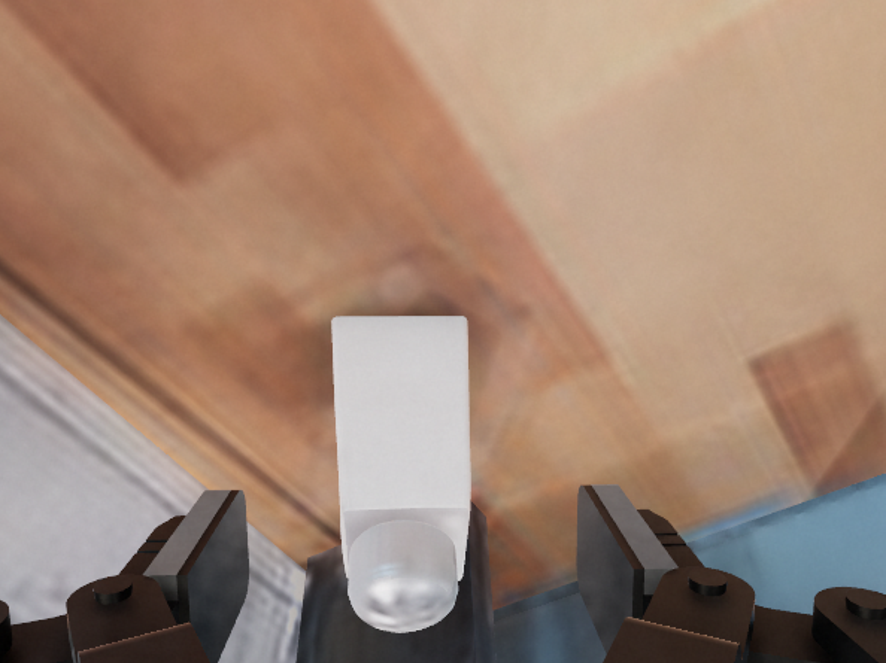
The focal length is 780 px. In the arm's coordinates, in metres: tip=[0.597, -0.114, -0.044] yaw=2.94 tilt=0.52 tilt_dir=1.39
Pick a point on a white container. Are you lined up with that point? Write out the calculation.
White container: at (404, 368)
Going straight down, the gripper lands at: (410, 452)
Gap right in the image ≈ 0.000 m
Gap up in the image ≈ 0.002 m
Image right, in the arm's axes = (cos(yaw), sin(yaw)) = (cos(2.94), sin(2.94)) = (-0.980, 0.200)
Image up, in the arm's axes = (-sin(yaw), cos(yaw)) = (-0.200, -0.980)
Move = gap right × image right + gap up × image up = 0.000 × (-0.980, 0.200) + 0.002 × (-0.200, -0.980) = (0.000, -0.002) m
New position = tip + move = (0.597, -0.114) + (0.000, -0.002) = (0.597, -0.116) m
Length of the move = √(0.000² + (-0.002)²) = 0.002 m
Lined up (within 0.02 m)? 0.002 < 0.02, so yes
